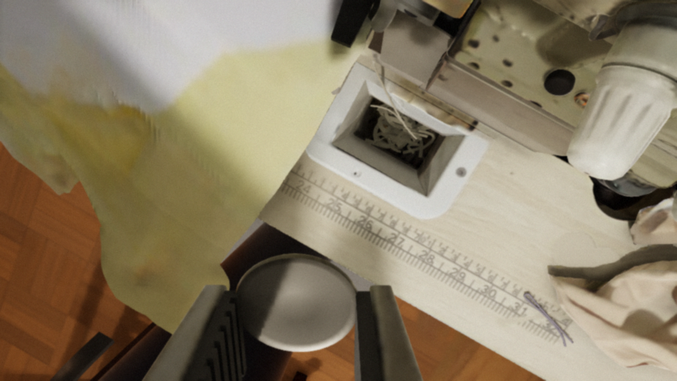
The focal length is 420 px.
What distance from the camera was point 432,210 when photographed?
29.4 cm

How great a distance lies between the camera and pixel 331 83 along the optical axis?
191mm

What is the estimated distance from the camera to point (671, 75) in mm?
102

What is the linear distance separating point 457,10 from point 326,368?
1257 mm

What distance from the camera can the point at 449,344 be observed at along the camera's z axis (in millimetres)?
1159

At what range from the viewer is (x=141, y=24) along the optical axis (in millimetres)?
216

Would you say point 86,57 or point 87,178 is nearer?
point 86,57

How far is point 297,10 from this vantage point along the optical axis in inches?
7.22

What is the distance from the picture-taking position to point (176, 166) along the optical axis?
0.26 metres

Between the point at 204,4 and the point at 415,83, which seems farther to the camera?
the point at 415,83

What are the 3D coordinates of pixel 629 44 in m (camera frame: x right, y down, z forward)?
(0.074, -0.037, 0.107)

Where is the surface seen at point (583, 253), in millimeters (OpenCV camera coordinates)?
(167, 43, 288)

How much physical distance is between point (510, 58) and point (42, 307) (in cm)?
159.2

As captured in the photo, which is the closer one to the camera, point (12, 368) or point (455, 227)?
point (455, 227)

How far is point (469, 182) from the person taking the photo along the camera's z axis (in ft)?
0.94

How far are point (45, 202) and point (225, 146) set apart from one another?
1290 mm

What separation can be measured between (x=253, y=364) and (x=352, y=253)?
248 mm
